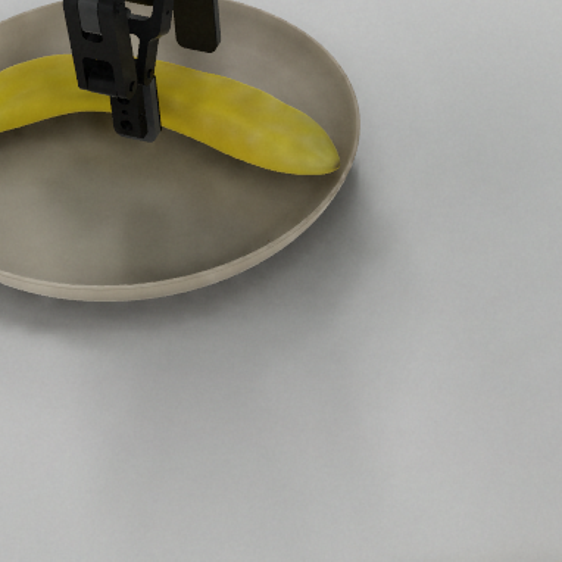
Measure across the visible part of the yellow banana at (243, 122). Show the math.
Actual span ≈ 3.5 cm
Edges: (231, 155), (257, 88)
Apparent span = √((257 − 231)² + (155 − 88)²) = 72 px
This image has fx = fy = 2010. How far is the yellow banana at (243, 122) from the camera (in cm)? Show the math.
Distance = focal length × actual span ÷ apparent span = 2010 × 3.5 ÷ 72 = 97.7 cm
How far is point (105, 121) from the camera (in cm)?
101.3
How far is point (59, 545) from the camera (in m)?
0.810
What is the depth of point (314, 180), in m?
0.983
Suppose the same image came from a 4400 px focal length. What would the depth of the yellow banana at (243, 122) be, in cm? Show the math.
Distance = focal length × actual span ÷ apparent span = 4400 × 3.5 ÷ 72 = 213.9 cm
